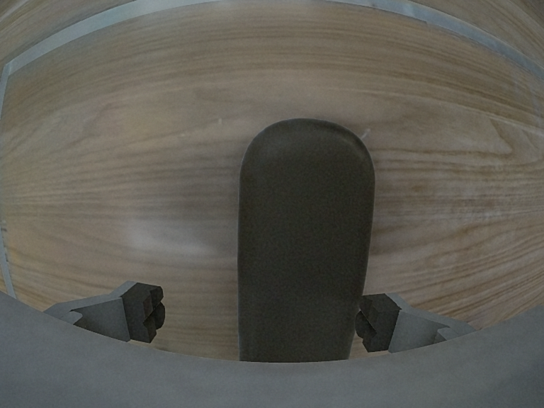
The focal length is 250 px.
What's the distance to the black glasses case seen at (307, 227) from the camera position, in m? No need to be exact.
0.10 m
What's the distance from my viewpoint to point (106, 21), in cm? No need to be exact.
12 cm
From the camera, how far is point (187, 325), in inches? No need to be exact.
6 in
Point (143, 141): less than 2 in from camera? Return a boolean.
False
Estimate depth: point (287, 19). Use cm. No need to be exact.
12 cm
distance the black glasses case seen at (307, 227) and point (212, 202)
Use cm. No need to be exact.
6 cm
